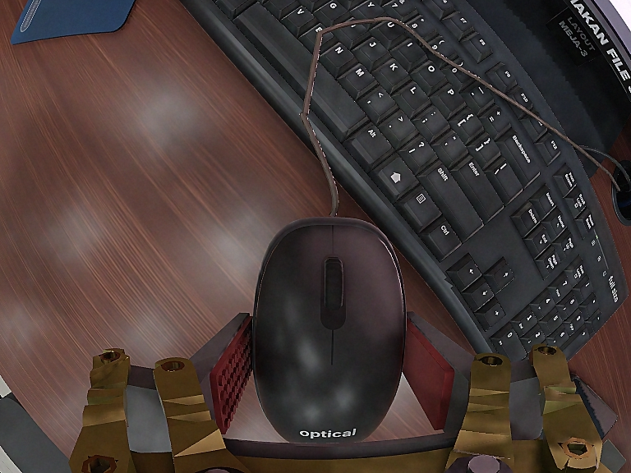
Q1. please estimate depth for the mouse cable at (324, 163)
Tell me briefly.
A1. 122 mm from the camera.

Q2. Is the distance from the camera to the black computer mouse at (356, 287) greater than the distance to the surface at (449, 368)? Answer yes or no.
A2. Yes

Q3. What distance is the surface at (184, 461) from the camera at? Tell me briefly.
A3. It's about 37 mm away.

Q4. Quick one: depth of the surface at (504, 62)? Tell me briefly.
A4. The depth is 165 mm.

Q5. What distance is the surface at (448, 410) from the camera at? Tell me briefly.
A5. Somewhere near 78 mm.

